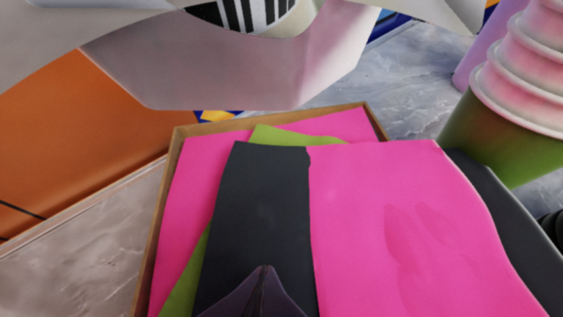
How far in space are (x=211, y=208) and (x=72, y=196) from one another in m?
0.211

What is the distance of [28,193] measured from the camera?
21.5 cm

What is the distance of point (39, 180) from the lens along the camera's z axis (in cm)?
21.4

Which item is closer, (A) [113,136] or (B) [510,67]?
(B) [510,67]

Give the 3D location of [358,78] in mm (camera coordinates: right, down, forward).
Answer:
(128, -134, 348)

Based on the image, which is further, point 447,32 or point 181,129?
point 447,32

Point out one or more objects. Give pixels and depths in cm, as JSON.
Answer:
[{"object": "paper cup", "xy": [533, 67], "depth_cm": 11.3}]

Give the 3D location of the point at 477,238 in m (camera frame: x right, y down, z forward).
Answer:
(0.109, 0.044, 0.116)

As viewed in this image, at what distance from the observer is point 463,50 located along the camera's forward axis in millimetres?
382

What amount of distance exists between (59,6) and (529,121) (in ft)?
0.637

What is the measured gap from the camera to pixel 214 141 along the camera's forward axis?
19.9cm

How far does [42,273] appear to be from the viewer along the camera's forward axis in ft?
0.607

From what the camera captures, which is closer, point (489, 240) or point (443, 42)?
point (489, 240)

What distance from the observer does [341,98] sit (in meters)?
0.315

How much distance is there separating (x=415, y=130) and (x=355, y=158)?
0.535ft

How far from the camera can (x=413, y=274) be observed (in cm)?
10.8

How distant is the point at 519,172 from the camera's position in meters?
0.147

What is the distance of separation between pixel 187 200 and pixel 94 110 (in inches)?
5.79
